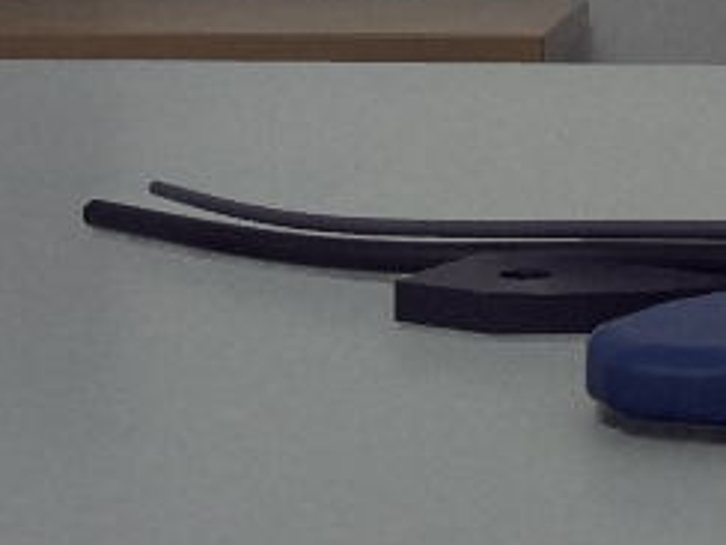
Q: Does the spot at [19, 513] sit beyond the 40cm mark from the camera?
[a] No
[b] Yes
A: a
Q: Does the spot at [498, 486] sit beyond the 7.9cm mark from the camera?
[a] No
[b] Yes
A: b
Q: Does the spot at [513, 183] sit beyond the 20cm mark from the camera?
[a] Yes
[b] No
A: a
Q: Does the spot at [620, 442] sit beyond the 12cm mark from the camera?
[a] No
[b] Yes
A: b
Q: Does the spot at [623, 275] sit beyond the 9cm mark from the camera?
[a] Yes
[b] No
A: a
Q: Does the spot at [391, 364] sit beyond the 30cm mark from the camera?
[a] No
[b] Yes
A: a
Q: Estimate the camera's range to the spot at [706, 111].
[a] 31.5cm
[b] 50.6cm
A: b
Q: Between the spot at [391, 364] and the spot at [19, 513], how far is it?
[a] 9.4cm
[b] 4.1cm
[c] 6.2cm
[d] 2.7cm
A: c
